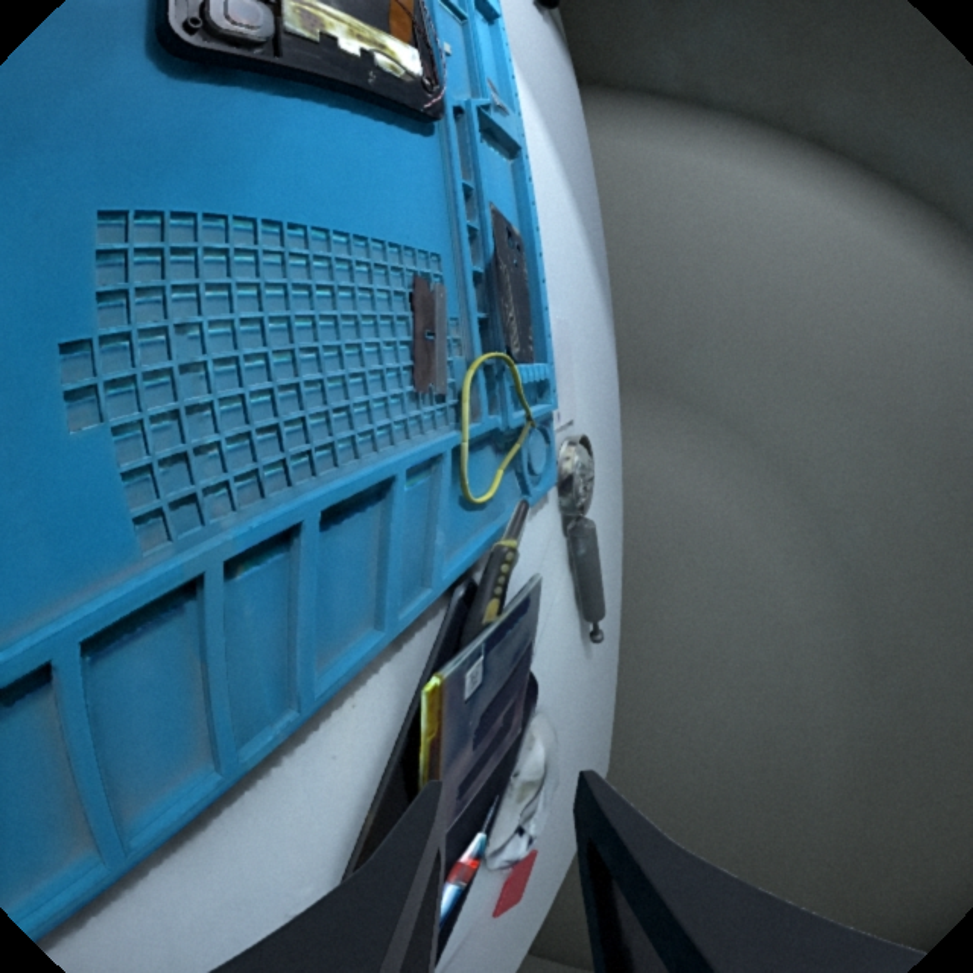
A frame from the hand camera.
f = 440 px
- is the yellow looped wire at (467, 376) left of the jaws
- Yes
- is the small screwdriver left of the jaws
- Yes
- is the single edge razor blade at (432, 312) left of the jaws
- Yes
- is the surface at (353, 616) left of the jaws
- Yes
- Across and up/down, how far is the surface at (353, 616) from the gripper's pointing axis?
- 4.1 cm left, 2.6 cm up
